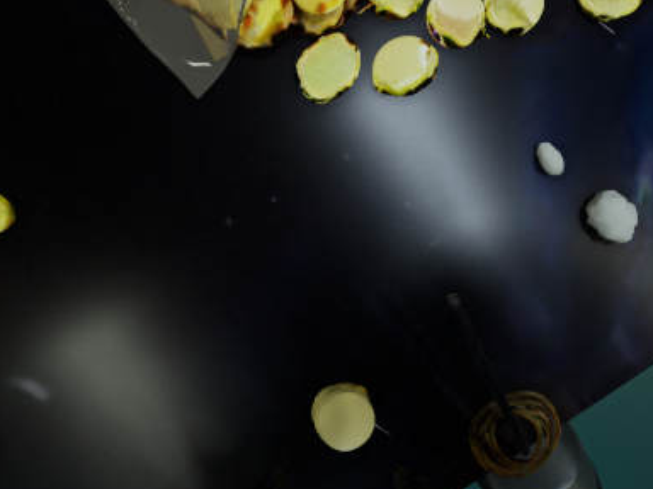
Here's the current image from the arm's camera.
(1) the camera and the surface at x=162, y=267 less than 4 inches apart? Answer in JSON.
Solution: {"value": false}
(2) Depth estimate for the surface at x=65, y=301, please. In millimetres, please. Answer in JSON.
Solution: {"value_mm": 235}
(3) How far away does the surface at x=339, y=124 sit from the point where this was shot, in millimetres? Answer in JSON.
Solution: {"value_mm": 232}
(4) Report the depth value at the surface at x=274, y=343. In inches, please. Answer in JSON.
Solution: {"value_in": 9.4}
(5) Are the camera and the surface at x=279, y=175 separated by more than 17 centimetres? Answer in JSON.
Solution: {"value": true}
